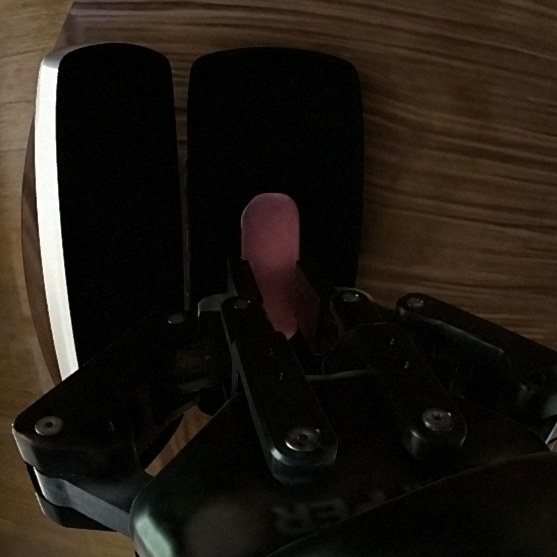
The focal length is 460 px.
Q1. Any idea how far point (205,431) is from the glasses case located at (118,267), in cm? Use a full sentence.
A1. The distance from point (205,431) to the glasses case located at (118,267) is 8.9 centimeters.

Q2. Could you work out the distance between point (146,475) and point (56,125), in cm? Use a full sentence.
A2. The distance from point (146,475) to point (56,125) is 8.0 centimeters.

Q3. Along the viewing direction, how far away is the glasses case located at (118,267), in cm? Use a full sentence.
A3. The camera sees the glasses case located at (118,267) at a depth of 15.3 centimeters.

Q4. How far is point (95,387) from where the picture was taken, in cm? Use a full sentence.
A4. Relative to the camera, point (95,387) sits at a depth of 8.7 centimeters.

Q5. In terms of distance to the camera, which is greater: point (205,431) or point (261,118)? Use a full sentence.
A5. Comparing point (205,431) with point (261,118), the object at greater depth is point (261,118).

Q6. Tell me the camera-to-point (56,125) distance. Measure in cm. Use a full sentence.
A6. Point (56,125) lies at roughly 9.4 centimeters from the camera.

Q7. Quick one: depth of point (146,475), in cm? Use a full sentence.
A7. Relative to the camera, point (146,475) sits at a depth of 7.8 centimeters.

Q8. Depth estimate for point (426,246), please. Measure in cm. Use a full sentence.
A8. Point (426,246) has a depth from the camera of 18.8 centimeters.

